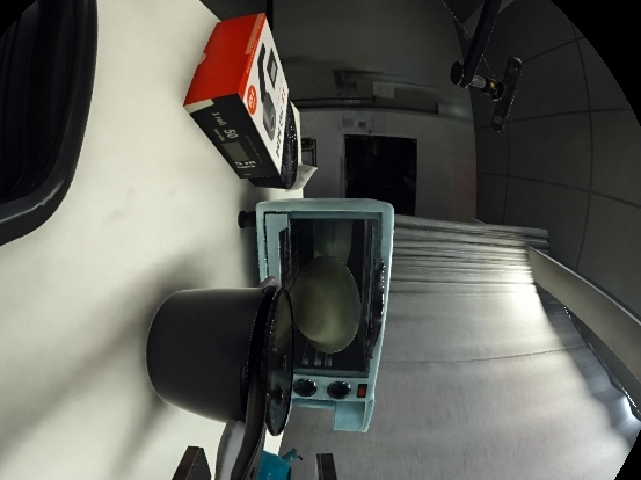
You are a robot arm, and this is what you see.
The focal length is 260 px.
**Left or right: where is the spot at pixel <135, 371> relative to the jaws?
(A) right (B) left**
(B) left

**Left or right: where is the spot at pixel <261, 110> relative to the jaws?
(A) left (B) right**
(A) left

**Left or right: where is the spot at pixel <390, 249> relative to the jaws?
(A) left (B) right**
(B) right

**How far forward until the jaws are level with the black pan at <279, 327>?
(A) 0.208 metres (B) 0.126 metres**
(B) 0.126 metres

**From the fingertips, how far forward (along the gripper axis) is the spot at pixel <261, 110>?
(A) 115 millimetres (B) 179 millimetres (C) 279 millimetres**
(B) 179 millimetres

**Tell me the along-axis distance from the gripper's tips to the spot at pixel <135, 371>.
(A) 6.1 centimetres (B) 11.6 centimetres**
(A) 6.1 centimetres

